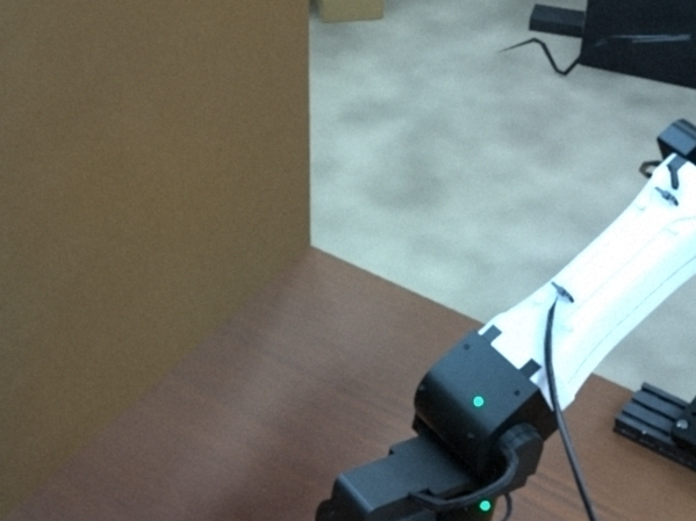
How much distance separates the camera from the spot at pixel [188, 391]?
1.37 meters
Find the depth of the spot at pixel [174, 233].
1.30 meters
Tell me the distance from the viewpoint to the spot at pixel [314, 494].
1.27 meters
